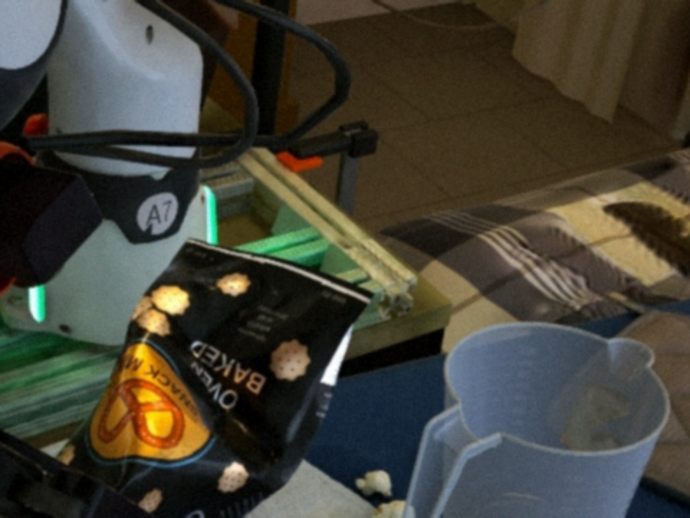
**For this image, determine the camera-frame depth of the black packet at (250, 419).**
roughly 0.689 m

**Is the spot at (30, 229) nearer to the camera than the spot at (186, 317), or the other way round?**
the spot at (30, 229)

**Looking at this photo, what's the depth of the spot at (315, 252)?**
roughly 1.322 m

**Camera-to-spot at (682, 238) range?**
roughly 1.614 m

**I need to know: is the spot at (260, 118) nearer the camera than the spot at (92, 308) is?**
no

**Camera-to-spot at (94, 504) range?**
roughly 0.541 m

